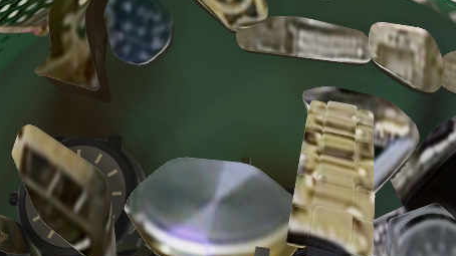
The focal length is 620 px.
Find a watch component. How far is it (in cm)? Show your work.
Location: (71, 188)
Edges: (50, 227), (98, 169)
Apparent span = sqrt((98 - 50)**2 + (227 - 169)**2) = 75 px
Real span ~ 1.9 cm
Distance from the camera = focal length * real span / apparent span = 620 * 1.9 / 75 = 15.7 cm
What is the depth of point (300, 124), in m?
0.202
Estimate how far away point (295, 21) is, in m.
0.208
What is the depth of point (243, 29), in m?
0.207
